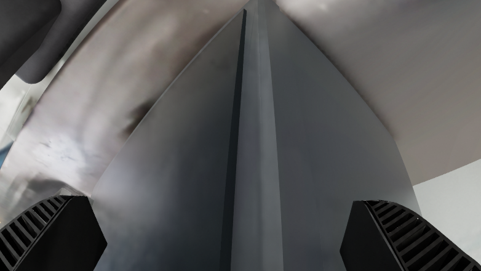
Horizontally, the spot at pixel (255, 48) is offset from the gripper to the right.
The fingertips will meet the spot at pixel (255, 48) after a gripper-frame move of 0.5 inches right, 1.6 inches up and 2.7 inches forward.
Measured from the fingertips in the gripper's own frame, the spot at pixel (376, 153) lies 4.4 inches right, 1.5 inches down and 4.0 inches forward.
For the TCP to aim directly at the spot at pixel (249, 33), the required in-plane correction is 0.4 inches right and 1.9 inches up.
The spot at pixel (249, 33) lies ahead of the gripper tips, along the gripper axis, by 3.7 inches.
